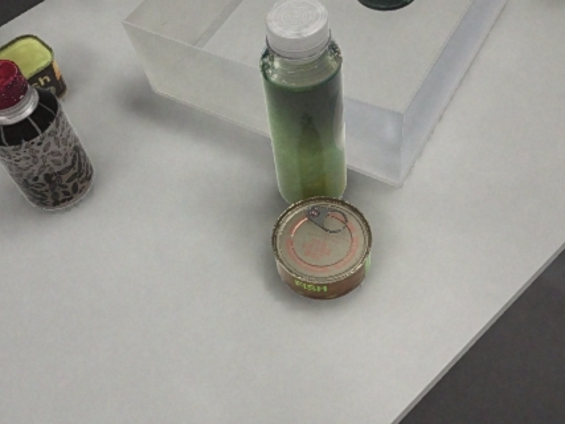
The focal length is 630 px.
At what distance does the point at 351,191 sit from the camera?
53.7cm

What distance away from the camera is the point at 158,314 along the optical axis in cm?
48.9

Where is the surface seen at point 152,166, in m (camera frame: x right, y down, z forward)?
(-0.118, -0.042, 0.573)

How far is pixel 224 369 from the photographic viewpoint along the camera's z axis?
0.46 metres

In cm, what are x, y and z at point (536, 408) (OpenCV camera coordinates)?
(46.9, 36.3, 118.1)

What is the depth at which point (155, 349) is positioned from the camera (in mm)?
473

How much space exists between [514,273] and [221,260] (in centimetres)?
22.6

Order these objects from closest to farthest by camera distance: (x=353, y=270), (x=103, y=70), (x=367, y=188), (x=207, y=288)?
(x=353, y=270), (x=207, y=288), (x=367, y=188), (x=103, y=70)

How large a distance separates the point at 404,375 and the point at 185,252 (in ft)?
0.65

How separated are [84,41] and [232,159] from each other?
0.804 feet

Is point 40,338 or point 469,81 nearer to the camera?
point 40,338

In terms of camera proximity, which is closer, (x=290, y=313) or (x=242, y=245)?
(x=290, y=313)

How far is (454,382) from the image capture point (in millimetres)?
1222

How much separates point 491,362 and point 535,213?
2.658ft

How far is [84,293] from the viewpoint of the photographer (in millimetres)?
505

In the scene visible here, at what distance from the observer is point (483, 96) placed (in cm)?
58.3

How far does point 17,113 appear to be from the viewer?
0.47m
